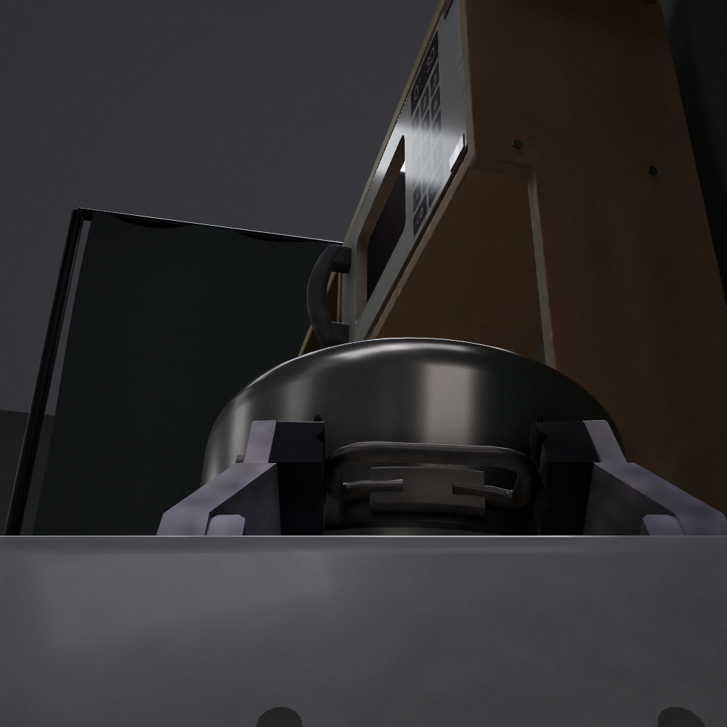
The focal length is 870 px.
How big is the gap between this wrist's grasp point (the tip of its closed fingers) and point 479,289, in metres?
0.350

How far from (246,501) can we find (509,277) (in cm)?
37.7

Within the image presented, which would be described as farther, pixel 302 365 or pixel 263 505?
pixel 302 365

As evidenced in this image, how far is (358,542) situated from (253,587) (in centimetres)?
1.7

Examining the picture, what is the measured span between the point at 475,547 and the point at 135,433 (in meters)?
1.377

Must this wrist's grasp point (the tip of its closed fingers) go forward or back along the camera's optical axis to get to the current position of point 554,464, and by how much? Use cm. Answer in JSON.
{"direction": "back", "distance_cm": 2.0}

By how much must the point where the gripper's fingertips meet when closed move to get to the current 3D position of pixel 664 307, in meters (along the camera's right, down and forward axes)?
(0.125, -0.043, 0.219)

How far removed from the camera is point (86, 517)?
4.452 feet

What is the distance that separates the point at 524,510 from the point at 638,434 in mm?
197

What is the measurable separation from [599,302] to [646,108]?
134 millimetres

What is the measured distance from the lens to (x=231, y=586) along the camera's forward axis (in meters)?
0.116

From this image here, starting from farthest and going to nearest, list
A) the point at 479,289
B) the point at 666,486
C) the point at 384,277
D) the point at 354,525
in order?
the point at 384,277 > the point at 479,289 > the point at 354,525 > the point at 666,486

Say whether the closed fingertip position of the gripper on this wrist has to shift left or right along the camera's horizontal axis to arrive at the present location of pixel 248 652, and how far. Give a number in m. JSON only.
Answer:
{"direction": "left", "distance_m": 0.027}

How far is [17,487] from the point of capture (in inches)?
53.64

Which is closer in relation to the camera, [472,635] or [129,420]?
[472,635]

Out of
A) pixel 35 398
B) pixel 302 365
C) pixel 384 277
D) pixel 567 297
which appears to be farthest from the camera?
pixel 35 398

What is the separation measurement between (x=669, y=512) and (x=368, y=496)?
0.061 metres

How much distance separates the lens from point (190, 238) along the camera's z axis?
163.7 cm

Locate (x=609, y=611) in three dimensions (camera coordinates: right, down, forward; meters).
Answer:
(0.032, 0.032, 0.112)

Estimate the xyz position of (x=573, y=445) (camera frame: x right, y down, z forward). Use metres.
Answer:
(0.040, 0.015, 0.164)

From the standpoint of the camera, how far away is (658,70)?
1.556ft

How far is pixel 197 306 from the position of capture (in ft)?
5.140

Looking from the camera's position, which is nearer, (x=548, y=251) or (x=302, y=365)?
(x=302, y=365)

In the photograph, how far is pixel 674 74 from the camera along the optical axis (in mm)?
476

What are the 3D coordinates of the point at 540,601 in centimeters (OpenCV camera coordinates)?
(2.3, 3.1, 11.4)

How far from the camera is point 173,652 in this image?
107 millimetres

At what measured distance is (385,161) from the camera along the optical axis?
0.604m
